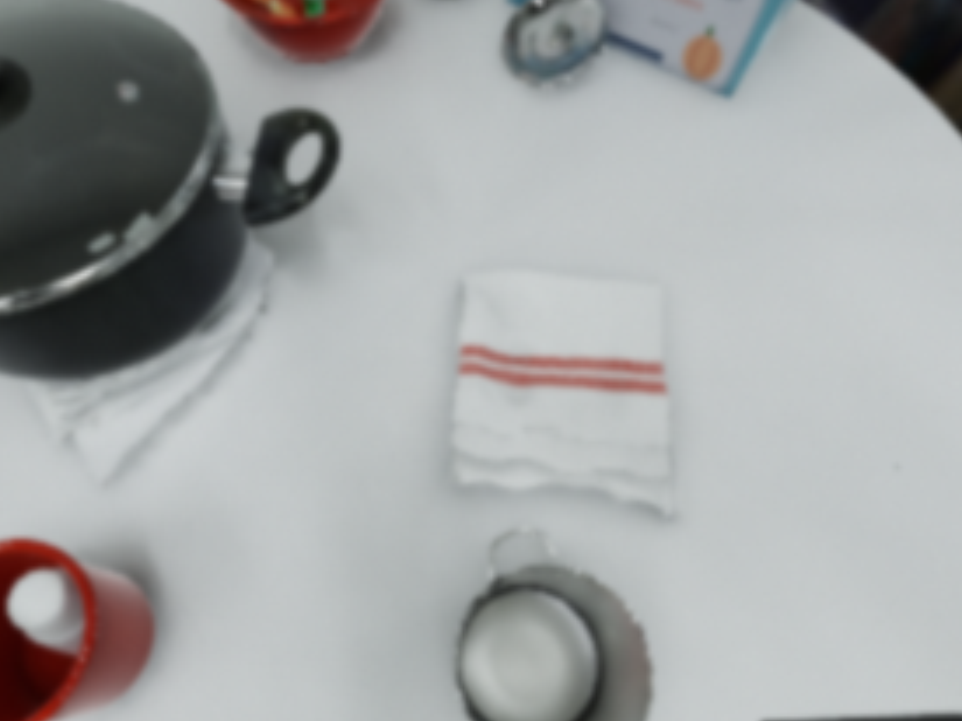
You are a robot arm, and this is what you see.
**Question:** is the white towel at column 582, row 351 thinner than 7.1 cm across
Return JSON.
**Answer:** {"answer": false}

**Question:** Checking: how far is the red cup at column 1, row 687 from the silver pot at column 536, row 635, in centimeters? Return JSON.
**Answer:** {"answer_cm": 29.9}

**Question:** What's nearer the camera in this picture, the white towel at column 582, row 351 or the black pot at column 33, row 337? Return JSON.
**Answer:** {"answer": "black pot"}

